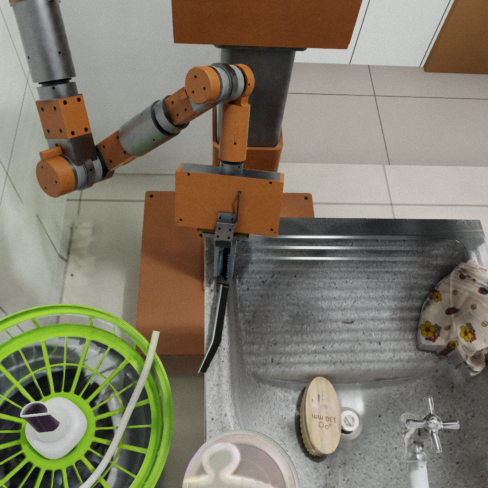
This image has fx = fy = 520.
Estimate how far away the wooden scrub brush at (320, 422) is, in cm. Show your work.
Physical size ~ 13.6 cm
Endpoints: (318, 377), (322, 456)
Apparent size = sqrt((322 - 318)**2 + (456 - 377)**2) = 79 px
Distance from the camera = focal length * physical size / apparent size = 520 * 13.6 / 79 = 89.5 cm
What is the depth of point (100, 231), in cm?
193.8
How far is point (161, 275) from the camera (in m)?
1.59
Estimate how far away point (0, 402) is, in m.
1.02
